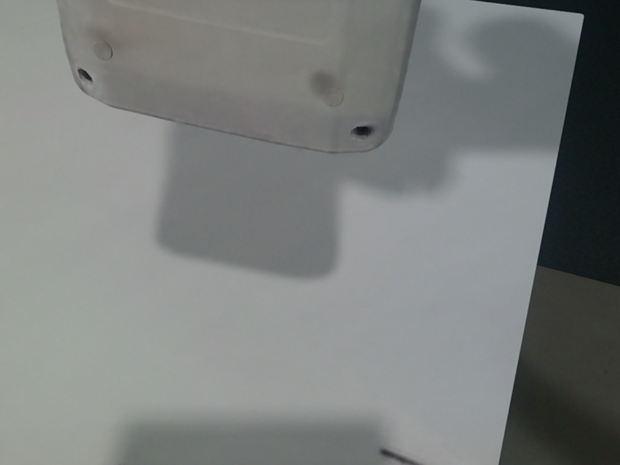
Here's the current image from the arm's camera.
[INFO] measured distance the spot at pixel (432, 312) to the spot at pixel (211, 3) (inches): 7.3
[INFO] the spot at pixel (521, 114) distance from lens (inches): 15.1
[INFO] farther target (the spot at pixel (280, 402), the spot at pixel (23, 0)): spot at pixel (23, 0)
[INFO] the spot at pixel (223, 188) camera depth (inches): 13.8
